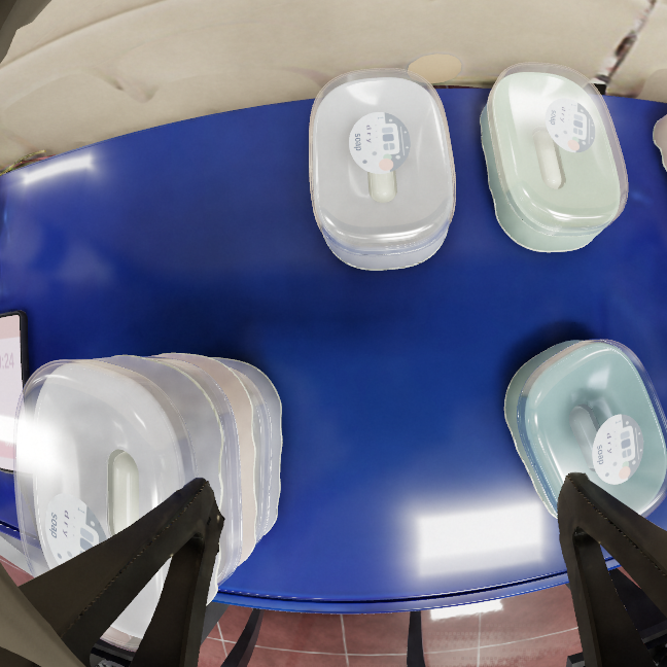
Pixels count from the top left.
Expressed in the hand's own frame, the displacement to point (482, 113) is 7.6 centimetres to the right, 9.9 centimetres up and 25.5 centimetres forward.
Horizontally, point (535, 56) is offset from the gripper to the right.
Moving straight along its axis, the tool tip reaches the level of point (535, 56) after 26.5 centimetres.
